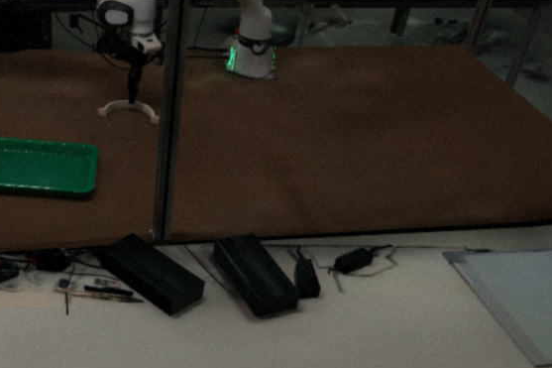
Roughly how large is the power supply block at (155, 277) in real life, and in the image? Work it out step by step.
True span ≈ 26.7 cm
Endpoints: (107, 245), (193, 302)
Apparent span = √((193 - 107)² + (302 - 245)²) = 103 px
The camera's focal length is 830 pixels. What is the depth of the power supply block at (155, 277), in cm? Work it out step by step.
Depth = focal length × true span / apparent span = 830 × 26.7 / 103 = 215.2 cm
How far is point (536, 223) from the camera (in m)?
2.453
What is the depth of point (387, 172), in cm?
259.2
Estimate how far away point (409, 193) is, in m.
2.502
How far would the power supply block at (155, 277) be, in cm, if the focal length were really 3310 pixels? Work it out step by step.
Depth = focal length × true span / apparent span = 3310 × 26.7 / 103 = 858.0 cm
